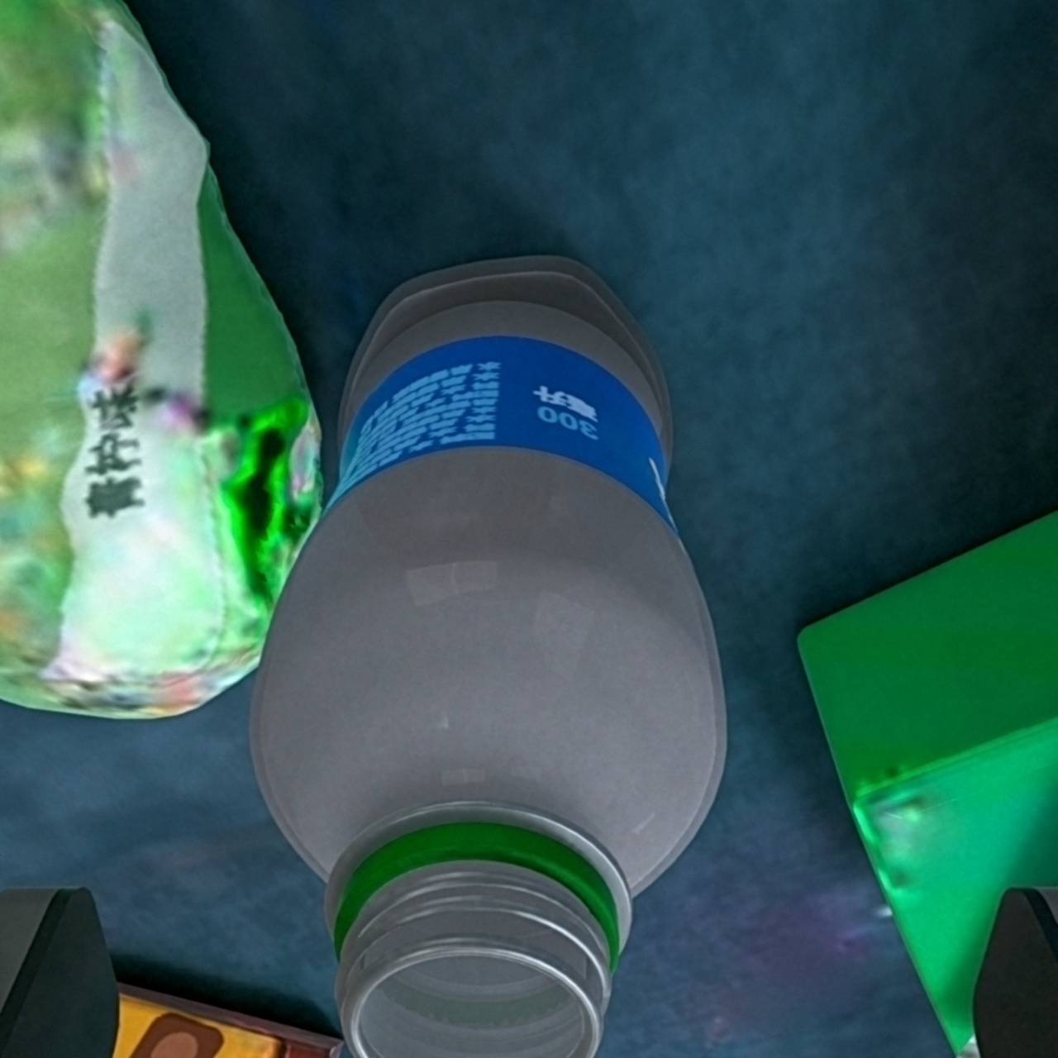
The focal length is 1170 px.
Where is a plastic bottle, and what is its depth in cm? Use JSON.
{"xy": [439, 798], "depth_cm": 12.1}
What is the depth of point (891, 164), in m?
0.22
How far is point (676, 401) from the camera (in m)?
0.25
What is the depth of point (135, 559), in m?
0.21
